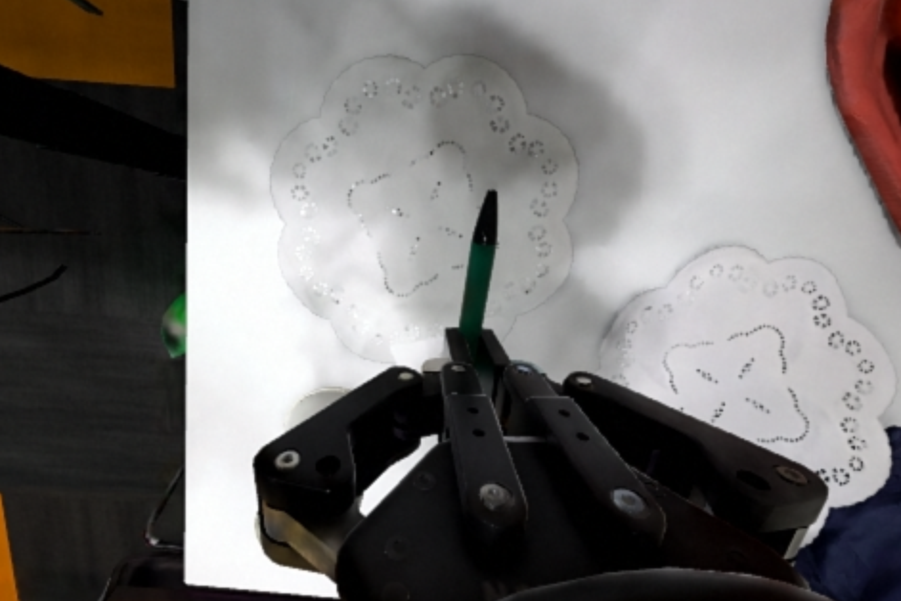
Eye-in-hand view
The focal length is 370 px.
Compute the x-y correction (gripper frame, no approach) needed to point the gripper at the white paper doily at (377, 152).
4.9 cm left / 9.5 cm up
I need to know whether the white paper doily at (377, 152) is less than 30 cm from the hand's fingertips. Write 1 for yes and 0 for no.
1
